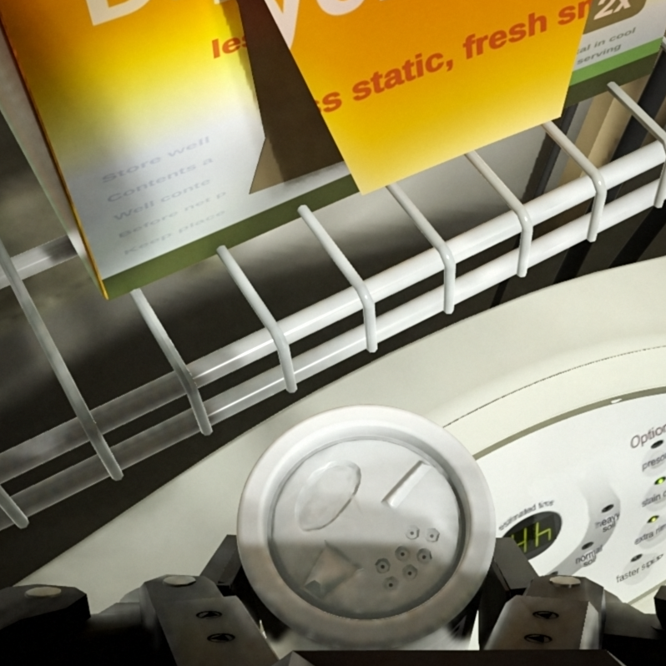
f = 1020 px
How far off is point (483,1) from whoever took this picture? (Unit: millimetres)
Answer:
Roughly 217 millimeters
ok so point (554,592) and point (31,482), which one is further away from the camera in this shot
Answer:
Point (31,482)
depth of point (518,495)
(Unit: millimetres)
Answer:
Roughly 437 millimeters
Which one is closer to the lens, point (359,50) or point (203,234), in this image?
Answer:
Point (359,50)
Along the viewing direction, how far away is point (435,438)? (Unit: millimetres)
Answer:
Roughly 167 millimeters
